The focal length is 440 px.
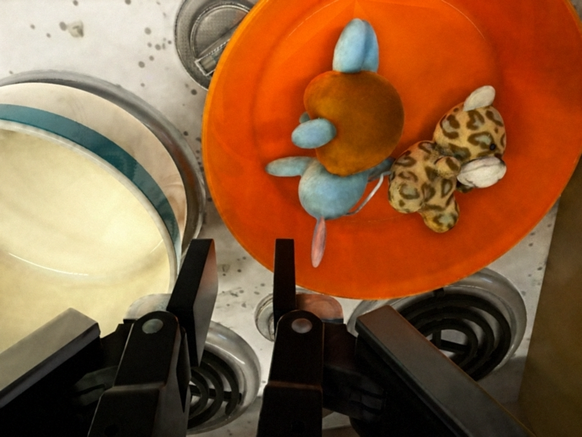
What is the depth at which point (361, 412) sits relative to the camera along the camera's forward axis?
0.346 ft

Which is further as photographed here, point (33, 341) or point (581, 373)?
point (581, 373)

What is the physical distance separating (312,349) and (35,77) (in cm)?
19.5

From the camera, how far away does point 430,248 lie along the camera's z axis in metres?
0.235

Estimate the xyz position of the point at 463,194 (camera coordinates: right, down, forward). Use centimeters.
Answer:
(9.2, -1.3, 23.6)

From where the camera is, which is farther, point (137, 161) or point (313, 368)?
point (137, 161)

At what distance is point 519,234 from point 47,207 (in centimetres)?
23.9

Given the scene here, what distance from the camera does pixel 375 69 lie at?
187 millimetres

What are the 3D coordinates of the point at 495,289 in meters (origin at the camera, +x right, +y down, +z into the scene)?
(0.139, 0.048, 0.298)

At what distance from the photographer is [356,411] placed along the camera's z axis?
10.6cm

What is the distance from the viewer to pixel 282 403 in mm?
81

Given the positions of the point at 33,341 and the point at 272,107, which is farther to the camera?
the point at 272,107

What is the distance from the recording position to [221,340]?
1.022ft

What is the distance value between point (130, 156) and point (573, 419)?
32.8 cm

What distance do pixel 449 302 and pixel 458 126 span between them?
0.465 ft

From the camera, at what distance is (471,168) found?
0.195 metres

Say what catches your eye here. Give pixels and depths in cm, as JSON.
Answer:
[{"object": "blue orange plush toy", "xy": [359, 138], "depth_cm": 17.5}, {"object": "beige spotted toy", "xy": [479, 134], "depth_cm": 19.1}]

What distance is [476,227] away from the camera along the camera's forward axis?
22.6cm
